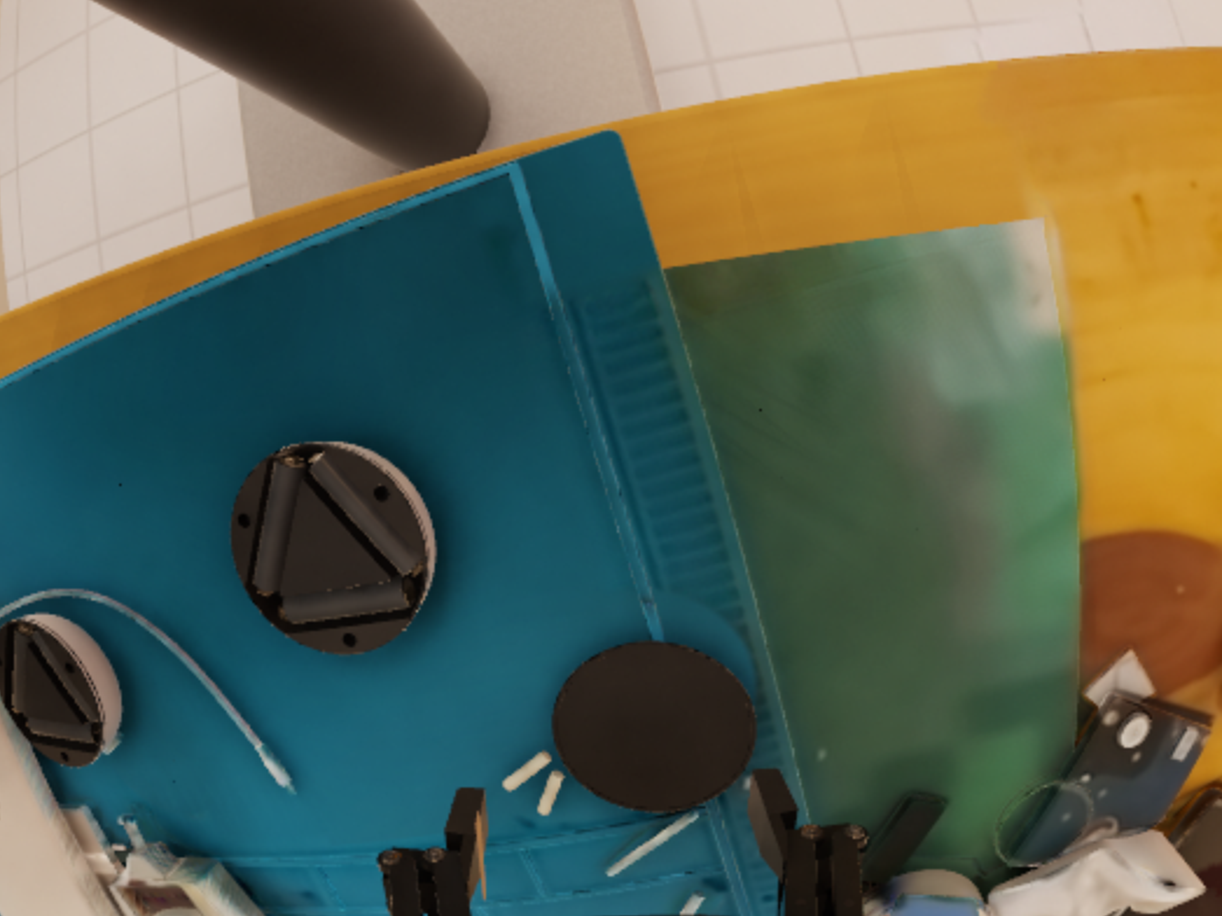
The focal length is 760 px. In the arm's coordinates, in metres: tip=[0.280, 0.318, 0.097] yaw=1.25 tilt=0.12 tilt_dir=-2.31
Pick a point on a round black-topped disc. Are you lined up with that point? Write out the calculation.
Round black-topped disc: at (318, 538)
Going straight down, the gripper lands at: (629, 717)
Gap right in the picture ≈ -0.090 m
Gap up in the picture ≈ 0.064 m
Picture right, in the arm's axes = (cos(yaw), sin(yaw)) = (cos(1.25), sin(1.25)) = (0.315, 0.949)
Picture up, in the arm's axes = (-sin(yaw), cos(yaw)) = (-0.949, 0.315)
Move = gap right · picture right + gap up · picture up = -0.090 · (0.315, 0.949) + 0.064 · (-0.949, 0.315) = (-0.089, -0.065) m
Goal = tip + move = (0.280, 0.318) + (-0.089, -0.065) = (0.191, 0.253) m
Length of the move = √((-0.089)² + (-0.065)²) = 0.110 m
Lined up (within 0.02 m)? 0.110 ≥ 0.02, so no
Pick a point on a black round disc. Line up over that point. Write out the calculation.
Black round disc: at (688, 713)
Going straight down, the gripper lands at: (629, 717)
Gap right in the picture ≈ 0.018 m
Gap up in the picture ≈ 0.002 m
Picture right, in the arm's axes = (cos(yaw), sin(yaw)) = (cos(1.25), sin(1.25)) = (0.315, 0.949)
Picture up, in the arm's axes = (-sin(yaw), cos(yaw)) = (-0.949, 0.315)
Move = gap right · picture right + gap up · picture up = 0.018 · (0.315, 0.949) + 0.002 · (-0.949, 0.315) = (0.004, 0.018) m
Goal = tip + move = (0.280, 0.318) + (0.004, 0.018) = (0.284, 0.336) m
Length of the move = √(0.004² + 0.018²) = 0.018 m
Lined up to begin with (within 0.02 m)? 0.018 < 0.02, so yes
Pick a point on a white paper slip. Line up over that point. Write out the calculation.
White paper slip: at (1118, 674)
Going straight down, the gripper lands at: (629, 717)
Gap right in the picture ≈ 0.180 m
Gap up in the picture ≈ -0.001 m
Picture right, in the arm's axes = (cos(yaw), sin(yaw)) = (cos(1.25), sin(1.25)) = (0.315, 0.949)
Picture up, in the arm's axes = (-sin(yaw), cos(yaw)) = (-0.949, 0.315)
Move = gap right · picture right + gap up · picture up = 0.180 · (0.315, 0.949) + (-0.001) · (-0.949, 0.315) = (0.058, 0.171) m
Goal = tip + move = (0.280, 0.318) + (0.058, 0.171) = (0.338, 0.489) m
Length of the move = √(0.058² + 0.171²) = 0.181 m
Lined up to begin with (within 0.02 m)? 0.181 ≥ 0.02, so no
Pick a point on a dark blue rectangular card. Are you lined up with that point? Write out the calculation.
Dark blue rectangular card: at (1129, 788)
Going straight down, the gripper lands at: (629, 717)
Gap right in the picture ≈ 0.197 m
Gap up in the picture ≈ -0.054 m
Picture right, in the arm's axes = (cos(yaw), sin(yaw)) = (cos(1.25), sin(1.25)) = (0.315, 0.949)
Picture up, in the arm's axes = (-sin(yaw), cos(yaw)) = (-0.949, 0.315)
Move = gap right · picture right + gap up · picture up = 0.197 · (0.315, 0.949) + (-0.054) · (-0.949, 0.315) = (0.113, 0.170) m
Goal = tip + move = (0.280, 0.318) + (0.113, 0.170) = (0.393, 0.488) m
Length of the move = √(0.113² + 0.170²) = 0.204 m
Lined up (within 0.02 m)? 0.204 ≥ 0.02, so no
